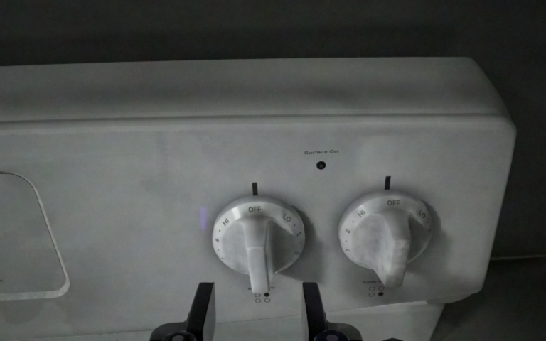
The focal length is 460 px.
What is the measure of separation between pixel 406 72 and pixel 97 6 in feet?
0.605

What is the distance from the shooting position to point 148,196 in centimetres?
25.4

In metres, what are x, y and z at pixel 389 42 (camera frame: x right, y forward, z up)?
(0.075, 0.294, 0.083)

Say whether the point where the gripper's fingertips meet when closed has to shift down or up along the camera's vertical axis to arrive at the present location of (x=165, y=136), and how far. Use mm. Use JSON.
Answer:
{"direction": "up", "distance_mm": 75}

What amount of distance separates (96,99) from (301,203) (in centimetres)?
12.5

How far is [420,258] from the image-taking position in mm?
281

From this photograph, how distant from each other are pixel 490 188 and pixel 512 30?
111mm

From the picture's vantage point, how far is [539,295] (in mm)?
460

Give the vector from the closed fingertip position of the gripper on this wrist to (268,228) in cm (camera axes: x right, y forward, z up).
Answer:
(0.4, 4.4, 2.6)

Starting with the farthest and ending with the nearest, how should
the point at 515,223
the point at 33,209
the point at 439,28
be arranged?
the point at 515,223 → the point at 439,28 → the point at 33,209

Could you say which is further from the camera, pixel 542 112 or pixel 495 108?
pixel 542 112

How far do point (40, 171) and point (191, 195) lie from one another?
3.18 inches

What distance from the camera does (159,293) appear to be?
290 mm

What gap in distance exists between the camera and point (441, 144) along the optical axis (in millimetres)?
242

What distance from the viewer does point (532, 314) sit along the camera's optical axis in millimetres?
446

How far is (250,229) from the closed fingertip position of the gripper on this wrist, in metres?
0.048

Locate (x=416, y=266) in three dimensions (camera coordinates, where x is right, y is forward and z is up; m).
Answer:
(0.089, 0.284, -0.060)

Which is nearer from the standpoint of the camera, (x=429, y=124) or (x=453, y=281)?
(x=429, y=124)

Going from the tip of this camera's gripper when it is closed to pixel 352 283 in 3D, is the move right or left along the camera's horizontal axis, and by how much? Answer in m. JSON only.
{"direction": "right", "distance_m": 0.057}

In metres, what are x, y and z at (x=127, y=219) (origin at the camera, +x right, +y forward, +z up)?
(-0.083, 0.261, -0.028)

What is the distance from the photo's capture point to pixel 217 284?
28.7cm

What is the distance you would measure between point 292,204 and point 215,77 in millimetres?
84

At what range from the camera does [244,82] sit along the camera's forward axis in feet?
0.838

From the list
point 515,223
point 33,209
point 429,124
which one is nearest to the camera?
point 429,124

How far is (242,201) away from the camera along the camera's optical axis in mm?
252

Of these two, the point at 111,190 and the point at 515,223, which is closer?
the point at 111,190

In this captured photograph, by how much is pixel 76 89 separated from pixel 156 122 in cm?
5.5
